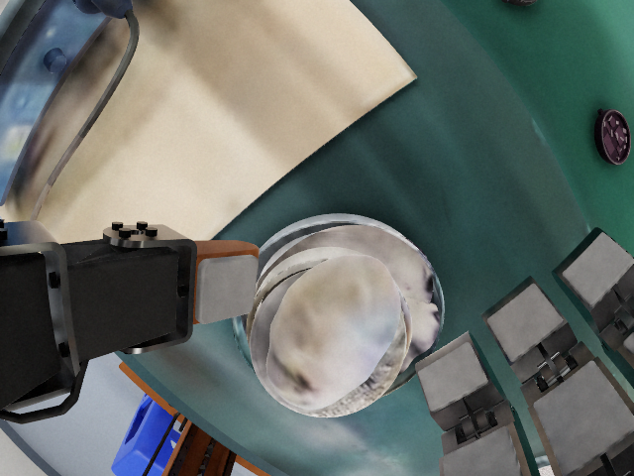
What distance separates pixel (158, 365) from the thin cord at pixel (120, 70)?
about 194 mm
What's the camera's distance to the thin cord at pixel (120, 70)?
about 118 mm
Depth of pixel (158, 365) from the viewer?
about 197 mm
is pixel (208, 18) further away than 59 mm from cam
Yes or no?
yes
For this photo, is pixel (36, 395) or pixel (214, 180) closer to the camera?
pixel (36, 395)
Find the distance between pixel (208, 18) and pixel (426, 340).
about 221 mm
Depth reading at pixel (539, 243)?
about 167 mm
